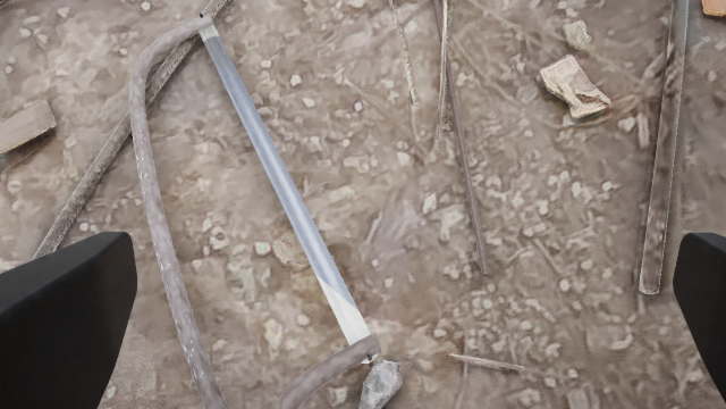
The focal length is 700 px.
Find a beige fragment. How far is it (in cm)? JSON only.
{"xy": [565, 85], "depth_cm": 51.4}
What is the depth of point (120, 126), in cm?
48.9
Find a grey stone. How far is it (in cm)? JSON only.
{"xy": [379, 381], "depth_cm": 41.2}
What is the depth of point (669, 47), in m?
0.521
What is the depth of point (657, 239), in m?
0.450
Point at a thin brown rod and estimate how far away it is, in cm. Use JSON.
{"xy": [466, 173], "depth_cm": 48.1}
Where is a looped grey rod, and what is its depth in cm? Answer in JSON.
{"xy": [354, 356], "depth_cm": 35.4}
